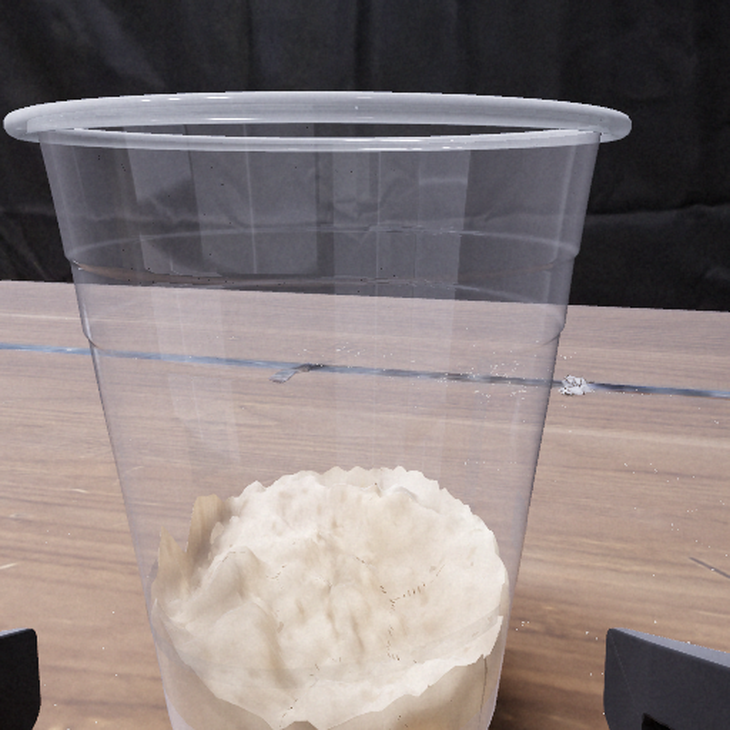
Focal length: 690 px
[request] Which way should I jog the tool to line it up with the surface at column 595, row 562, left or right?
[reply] right
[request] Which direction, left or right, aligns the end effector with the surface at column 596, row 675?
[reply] right
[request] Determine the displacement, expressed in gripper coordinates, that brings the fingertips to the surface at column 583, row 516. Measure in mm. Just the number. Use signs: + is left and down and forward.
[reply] (-84, 23, 134)
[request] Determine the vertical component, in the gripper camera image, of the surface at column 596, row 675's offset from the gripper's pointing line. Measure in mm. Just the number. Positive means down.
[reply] 35
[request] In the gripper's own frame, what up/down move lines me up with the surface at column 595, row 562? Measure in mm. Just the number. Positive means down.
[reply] 27
